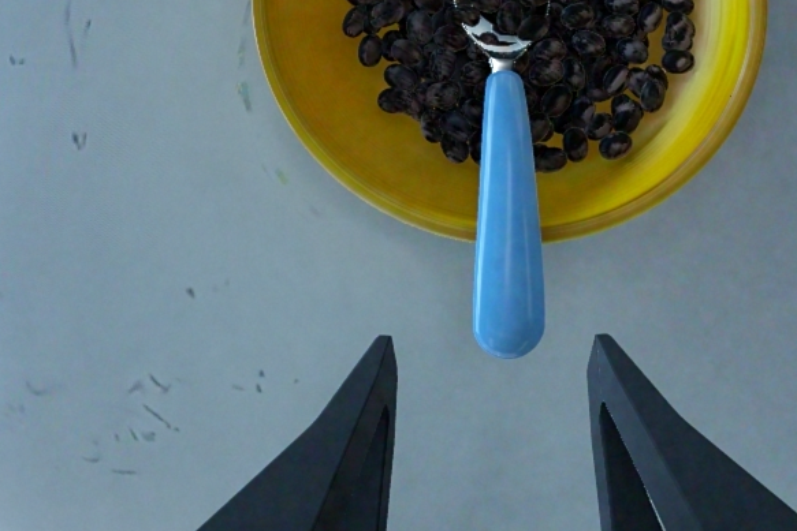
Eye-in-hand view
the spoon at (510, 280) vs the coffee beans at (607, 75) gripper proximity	The spoon.
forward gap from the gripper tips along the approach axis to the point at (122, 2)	126 millimeters.
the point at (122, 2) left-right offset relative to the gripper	Left 158 millimeters.
